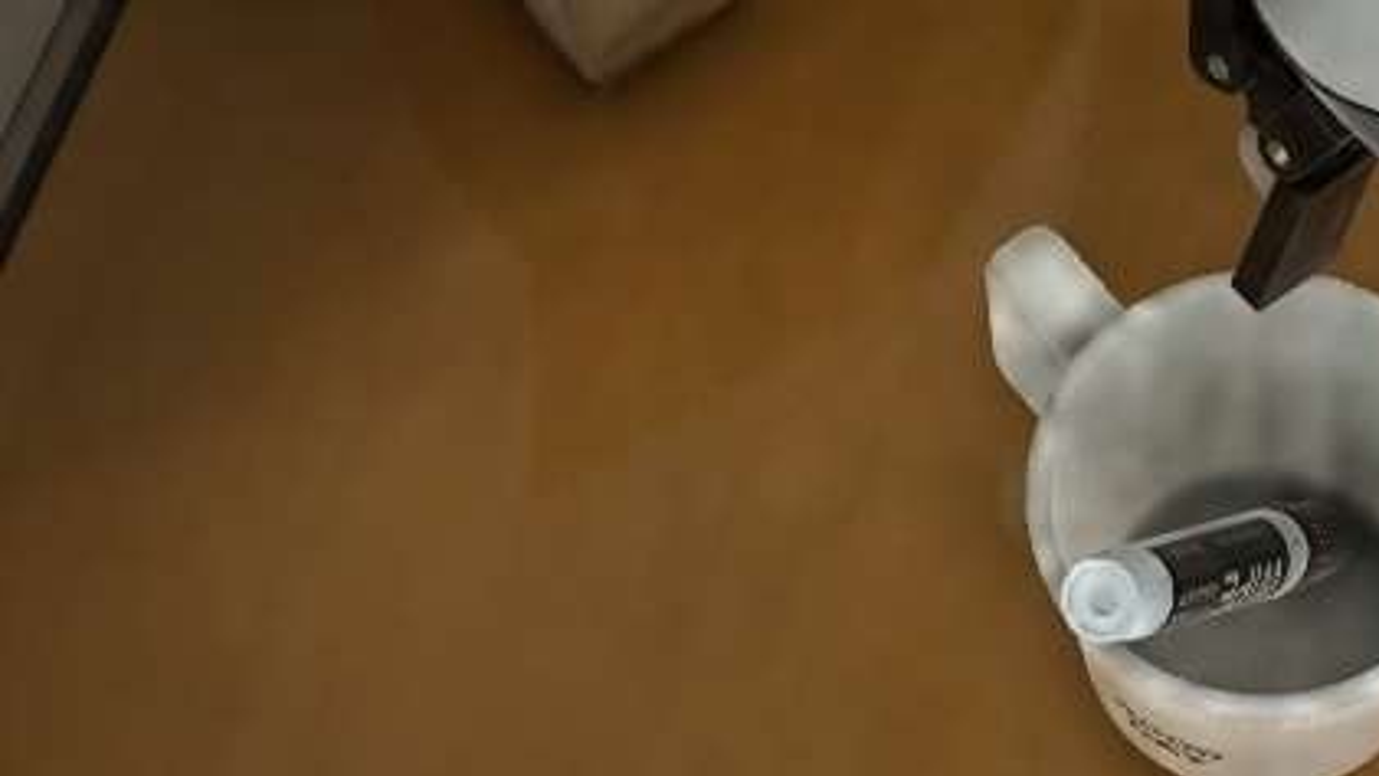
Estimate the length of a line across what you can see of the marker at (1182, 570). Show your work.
Physical span ≈ 1.8 cm
Edge pixels: (1172, 534), (1197, 621)
Span in the image = √((1197 - 1172)² + (621 - 534)²) = 91 px
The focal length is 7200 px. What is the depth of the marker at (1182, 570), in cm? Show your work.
Distance = focal length × physical span / span in the image = 7200 × 1.8 / 91 = 142.4 cm
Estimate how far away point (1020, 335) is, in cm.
149.3
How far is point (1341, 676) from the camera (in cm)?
151.2
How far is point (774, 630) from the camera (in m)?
1.524
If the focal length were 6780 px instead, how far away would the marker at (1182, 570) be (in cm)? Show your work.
Distance = focal length × physical span / span in the image = 6780 × 1.8 / 91 = 134.1 cm
